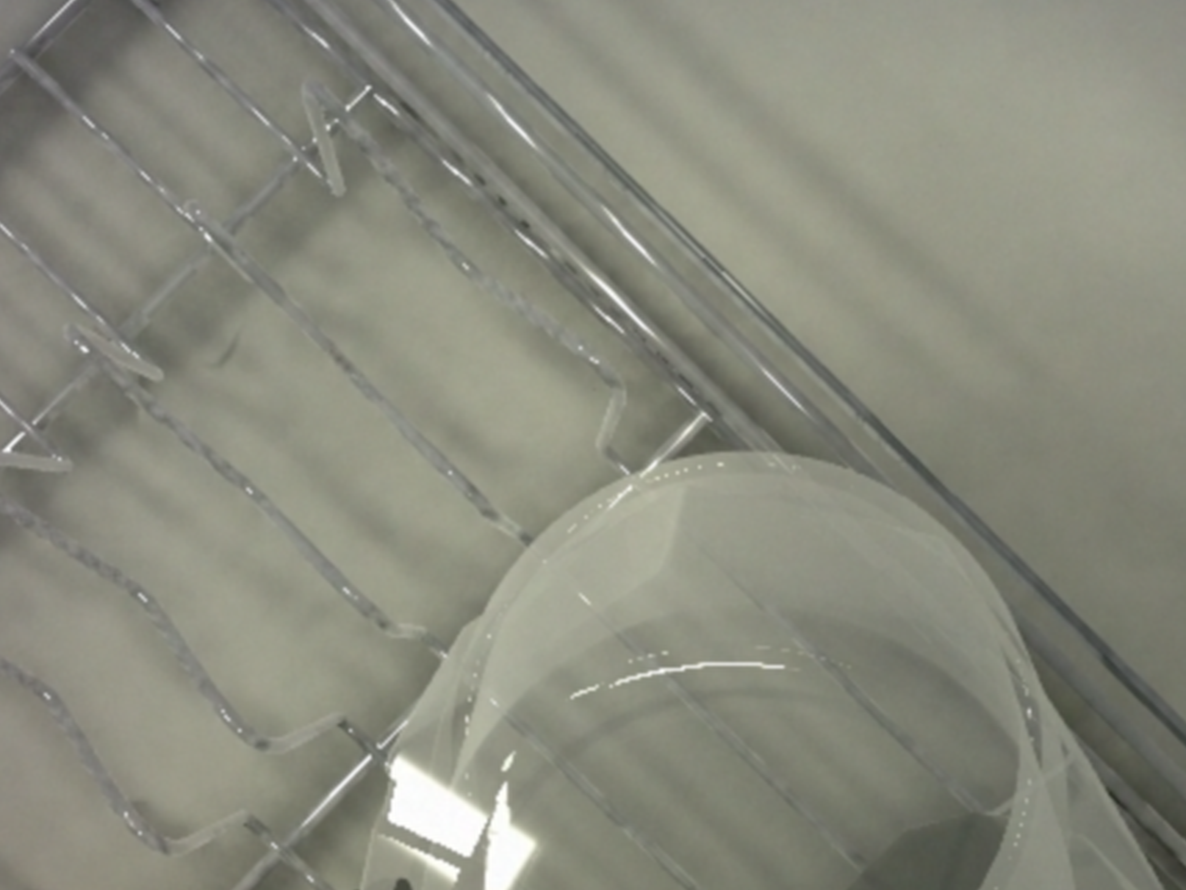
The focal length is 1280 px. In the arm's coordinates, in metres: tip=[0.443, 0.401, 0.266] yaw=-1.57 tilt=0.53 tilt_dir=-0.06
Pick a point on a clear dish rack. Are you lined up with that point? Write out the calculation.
Clear dish rack: at (369, 90)
Where the gripper would land: (704, 616)
Error right in the image ≈ -0.078 m
Error up in the image ≈ 0.126 m
Image right, in the arm's axes = (cos(yaw), sin(yaw)) = (cos(-1.57), sin(-1.57)) = (0.001, -1.000)
Image up, in the arm's axes = (-sin(yaw), cos(yaw)) = (1.000, 0.001)
Move = error right × image right + error up × image up = -0.078 × (0.001, -1.000) + 0.126 × (1.000, 0.001) = (0.126, 0.078) m
Goal = tip + move = (0.443, 0.401) + (0.126, 0.078) = (0.569, 0.479) m
Length of the move = √(0.126² + 0.078²) = 0.148 m
Lined up (within 0.02 m)? 0.148 ≥ 0.02, so no
